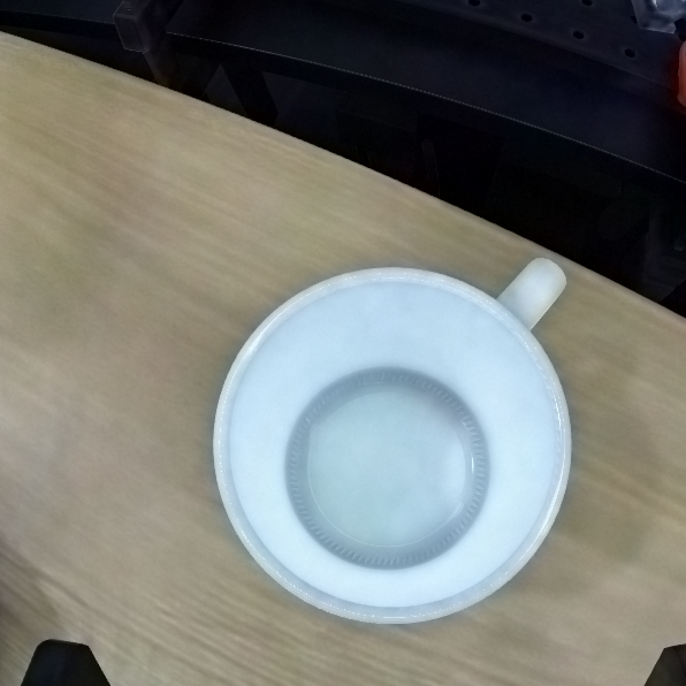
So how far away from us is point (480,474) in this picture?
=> 210 millimeters.
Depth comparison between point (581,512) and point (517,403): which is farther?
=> Point (581,512).
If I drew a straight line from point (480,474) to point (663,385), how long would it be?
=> 82 millimeters.
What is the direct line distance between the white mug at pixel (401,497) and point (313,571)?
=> 71 millimeters.
